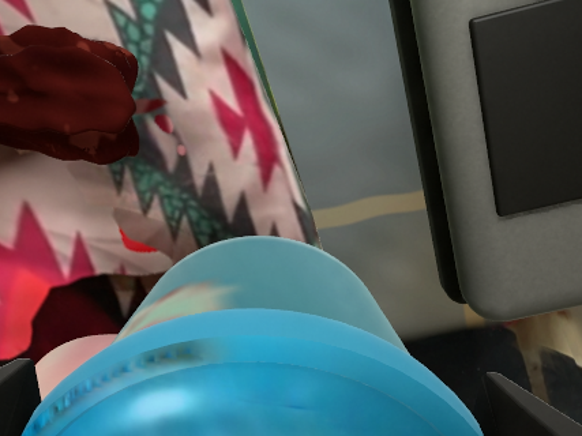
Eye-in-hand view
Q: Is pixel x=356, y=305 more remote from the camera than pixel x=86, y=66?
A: no
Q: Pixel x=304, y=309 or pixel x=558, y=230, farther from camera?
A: pixel x=558, y=230
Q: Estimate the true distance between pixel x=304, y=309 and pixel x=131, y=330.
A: 4.0 cm
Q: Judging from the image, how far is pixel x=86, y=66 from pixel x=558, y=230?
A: 53.3 cm
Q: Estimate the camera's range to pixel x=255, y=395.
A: 10.1 cm
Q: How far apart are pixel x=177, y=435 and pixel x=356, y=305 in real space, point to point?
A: 5.4 cm
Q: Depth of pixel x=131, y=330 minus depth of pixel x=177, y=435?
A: 2.5 cm
